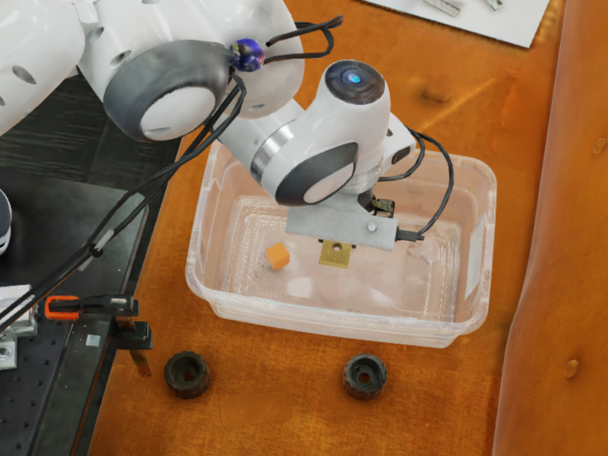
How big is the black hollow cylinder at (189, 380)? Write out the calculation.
True span ≈ 6.5 cm
Edge pixels: (176, 353), (197, 396)
Apparent span = √((197 − 176)² + (396 − 353)²) = 48 px
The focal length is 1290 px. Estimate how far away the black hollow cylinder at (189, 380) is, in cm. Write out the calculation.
Distance = focal length × true span / apparent span = 1290 × 6.5 / 48 = 174.7 cm
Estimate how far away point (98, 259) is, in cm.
153.9
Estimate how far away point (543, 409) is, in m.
1.574
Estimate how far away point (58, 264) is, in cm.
153.7
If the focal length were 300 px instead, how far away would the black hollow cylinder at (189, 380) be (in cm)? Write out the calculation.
Distance = focal length × true span / apparent span = 300 × 6.5 / 48 = 40.6 cm
